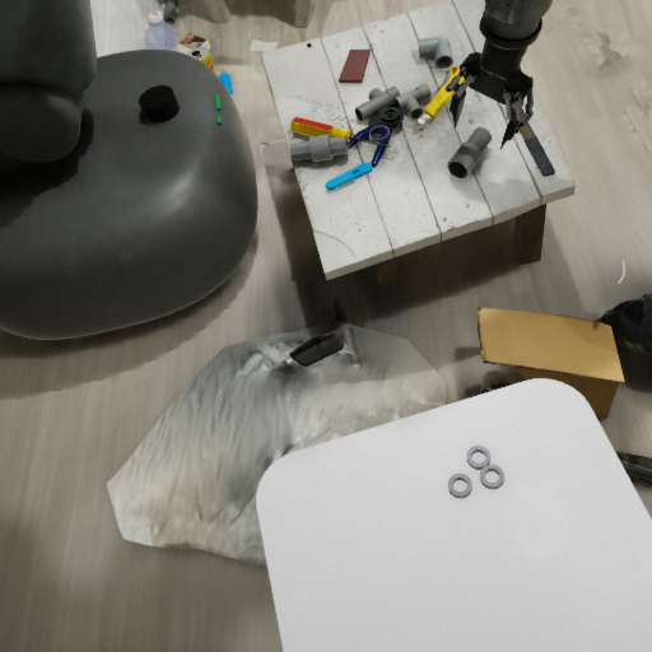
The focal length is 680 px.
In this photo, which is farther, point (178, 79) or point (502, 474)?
point (178, 79)

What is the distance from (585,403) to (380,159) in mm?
484

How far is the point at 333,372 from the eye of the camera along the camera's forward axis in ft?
3.537

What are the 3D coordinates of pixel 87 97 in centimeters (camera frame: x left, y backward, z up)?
(42.6, -121.9, 40.7)

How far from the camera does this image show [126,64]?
1.264 m

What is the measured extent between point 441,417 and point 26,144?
0.748 meters

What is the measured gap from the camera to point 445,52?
112.7 centimetres

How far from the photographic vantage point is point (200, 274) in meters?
1.133

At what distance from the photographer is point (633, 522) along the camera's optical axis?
70.1cm

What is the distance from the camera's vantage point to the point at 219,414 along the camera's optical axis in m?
1.072

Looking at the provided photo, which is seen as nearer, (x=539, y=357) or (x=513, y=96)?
(x=513, y=96)

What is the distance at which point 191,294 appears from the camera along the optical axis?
3.792 feet

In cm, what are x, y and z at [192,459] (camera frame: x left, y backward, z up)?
(20.4, -104.8, -20.4)

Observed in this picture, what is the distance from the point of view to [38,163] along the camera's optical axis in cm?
113.1

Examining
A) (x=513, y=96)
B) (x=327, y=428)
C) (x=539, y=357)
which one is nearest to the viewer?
(x=513, y=96)

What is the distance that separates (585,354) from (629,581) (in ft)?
1.043

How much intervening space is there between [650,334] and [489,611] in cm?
45.5
